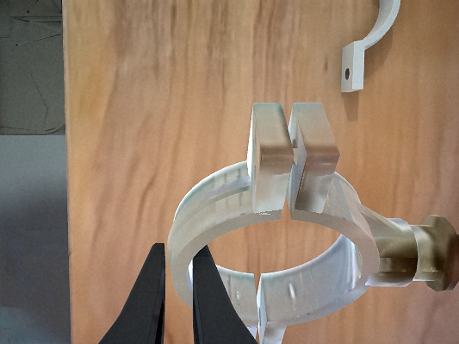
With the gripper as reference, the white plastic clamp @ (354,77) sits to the right.
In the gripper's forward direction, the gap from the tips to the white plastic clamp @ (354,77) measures 10.3 centimeters.
